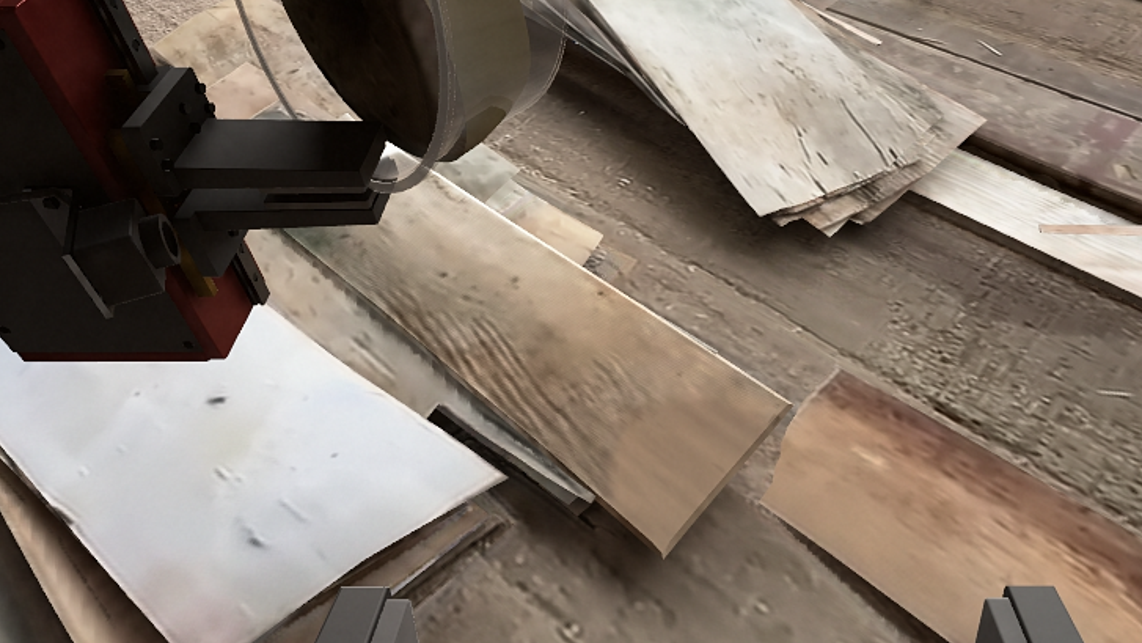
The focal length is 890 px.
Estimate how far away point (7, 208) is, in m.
0.29
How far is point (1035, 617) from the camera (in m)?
0.12
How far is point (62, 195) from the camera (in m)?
0.28
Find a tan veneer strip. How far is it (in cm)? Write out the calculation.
Position in the image: (498, 332)
Opposite edges: (471, 391), (579, 264)
Apparent size = √((579 - 471)² + (391 - 264)²) = 167 px
Real size ≈ 9.9 cm
Depth = focal length × real size / apparent size = 890 × 9.9 / 167 = 52.8 cm
